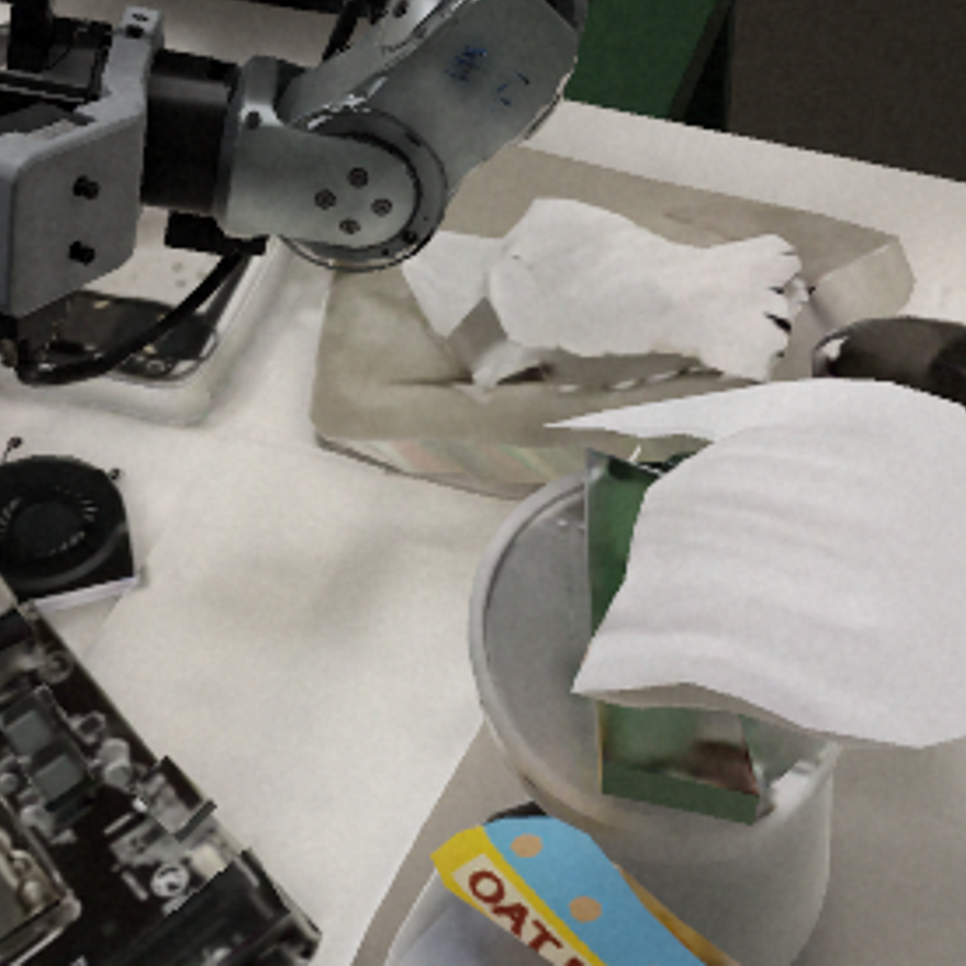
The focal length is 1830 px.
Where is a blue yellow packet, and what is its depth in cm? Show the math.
Pixel: (488, 869)
Edge pixels: (537, 951), (605, 856)
Span in pixels = √((605 - 537)² + (951 - 856)²) = 117 px
Physical span ≈ 2.7 cm
Depth = focal length · physical span / span in pixels = 1830 · 2.7 / 117 = 42.2 cm
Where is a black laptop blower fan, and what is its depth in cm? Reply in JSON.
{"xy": [33, 537], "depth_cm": 65.5}
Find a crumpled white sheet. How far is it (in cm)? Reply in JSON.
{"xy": [729, 302], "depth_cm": 67.5}
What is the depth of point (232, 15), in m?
0.855
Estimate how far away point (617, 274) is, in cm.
68.9
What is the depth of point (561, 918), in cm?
43.9
